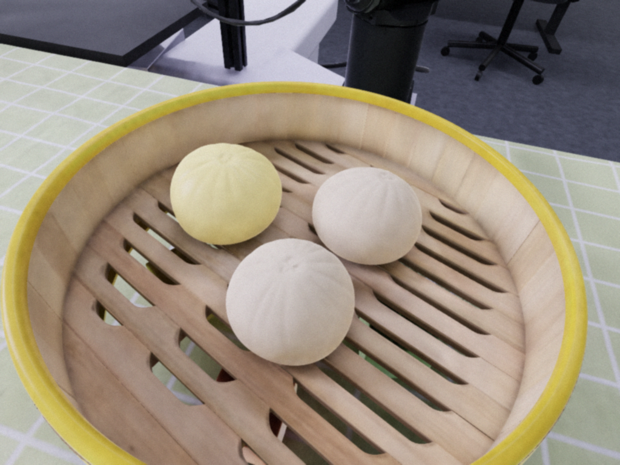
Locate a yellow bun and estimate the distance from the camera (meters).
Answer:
(211, 189), 0.164 meters

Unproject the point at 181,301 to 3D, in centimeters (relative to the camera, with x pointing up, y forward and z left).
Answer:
(-3.0, 16.2, 5.6)

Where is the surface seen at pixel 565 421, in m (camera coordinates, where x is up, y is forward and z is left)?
(-0.098, 0.192, -0.133)

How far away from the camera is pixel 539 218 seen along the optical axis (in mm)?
162

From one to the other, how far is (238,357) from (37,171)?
263 millimetres

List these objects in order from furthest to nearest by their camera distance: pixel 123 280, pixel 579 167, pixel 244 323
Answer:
pixel 579 167, pixel 123 280, pixel 244 323

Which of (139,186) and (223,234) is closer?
(223,234)

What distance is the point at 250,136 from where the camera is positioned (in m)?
0.246

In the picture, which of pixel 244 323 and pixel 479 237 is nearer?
pixel 244 323

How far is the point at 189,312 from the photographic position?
0.521 feet

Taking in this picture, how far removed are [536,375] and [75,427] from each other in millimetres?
149

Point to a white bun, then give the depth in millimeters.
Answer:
(304, 296), 127 millimeters

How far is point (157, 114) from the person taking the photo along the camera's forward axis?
0.646 ft

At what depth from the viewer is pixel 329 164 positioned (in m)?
0.238

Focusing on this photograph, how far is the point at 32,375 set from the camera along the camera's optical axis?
0.098 meters

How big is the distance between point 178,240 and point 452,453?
14.8cm

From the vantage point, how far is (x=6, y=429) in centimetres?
17.1

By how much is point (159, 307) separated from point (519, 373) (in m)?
0.153

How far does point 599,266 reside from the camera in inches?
10.47
